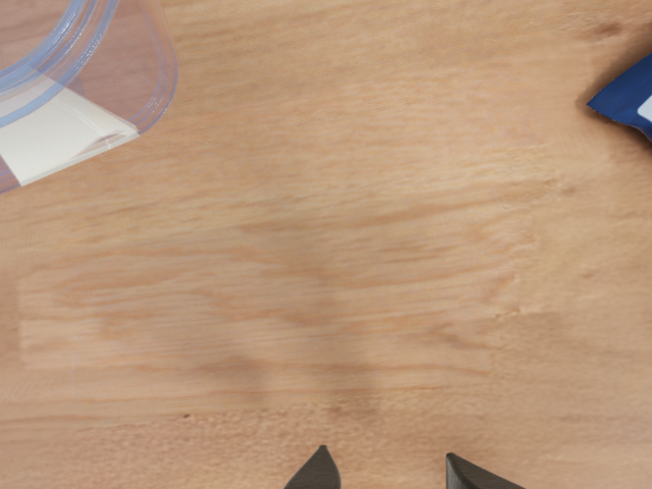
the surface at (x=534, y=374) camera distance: 17.1 centimetres
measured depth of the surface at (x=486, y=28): 18.4 centimetres
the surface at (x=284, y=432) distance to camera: 17.9 centimetres
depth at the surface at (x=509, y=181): 17.8 centimetres
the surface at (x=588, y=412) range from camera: 16.8 centimetres
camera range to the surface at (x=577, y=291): 17.2 centimetres
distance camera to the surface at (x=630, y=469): 16.4 centimetres
